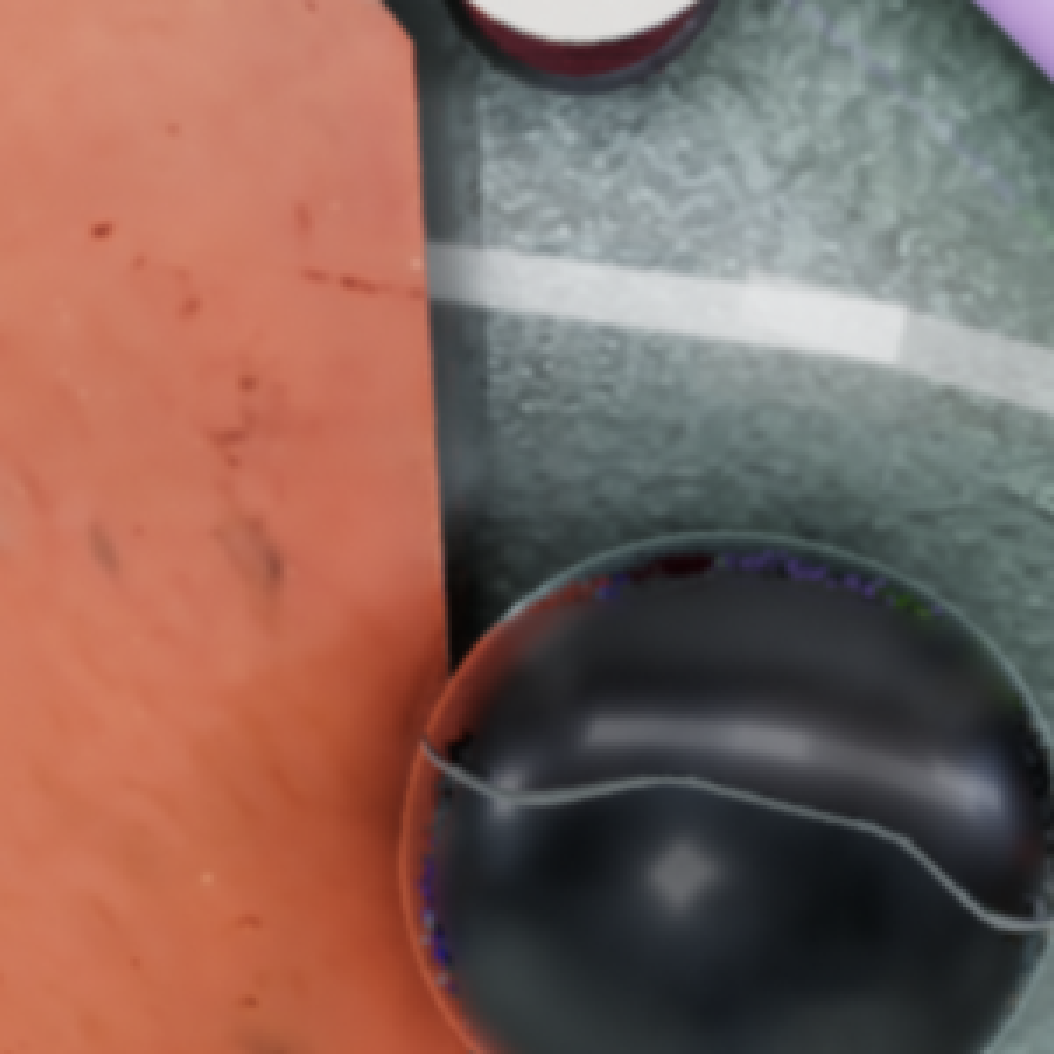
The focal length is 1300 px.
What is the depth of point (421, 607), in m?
0.138
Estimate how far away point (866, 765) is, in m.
0.115
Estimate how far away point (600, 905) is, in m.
0.118
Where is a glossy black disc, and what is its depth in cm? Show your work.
Location: (751, 761)
Opposite edges: (420, 744), (1046, 953)
Size in the image = sqrt((1046 - 420)^2 + (953 - 744)^2) = 660 px
Real size ≈ 6.3 cm
Distance = focal length * real size / size in the image = 1300 * 6.3 / 660 = 12.4 cm
